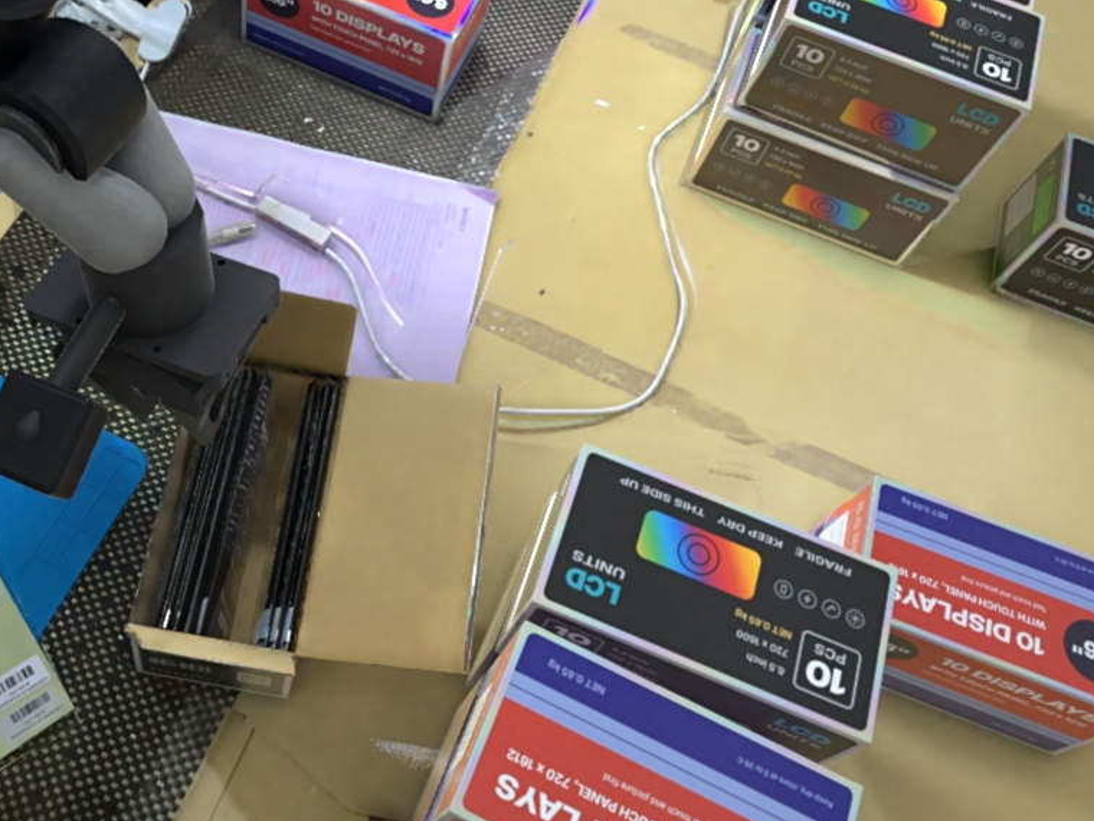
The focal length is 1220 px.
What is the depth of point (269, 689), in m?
0.735
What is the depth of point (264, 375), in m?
0.756
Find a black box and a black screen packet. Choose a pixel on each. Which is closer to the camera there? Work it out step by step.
Black box: pixel (943, 92), depth ≈ 83.7 cm
Black screen packet: pixel (210, 487), depth ≈ 71.5 cm
Comparison: 71.5 < 83.7
Closer to the camera: black screen packet
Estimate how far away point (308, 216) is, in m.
0.924
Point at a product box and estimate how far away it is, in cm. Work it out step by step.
Location: (835, 190)
Edges: (713, 99), (907, 257)
Size in pixels = sqrt((907 - 713)^2 + (257 - 99)^2) = 250 px
Physical size ≈ 19.5 cm
Depth = focal length * physical size / size in pixels = 1220 * 19.5 / 250 = 95.2 cm
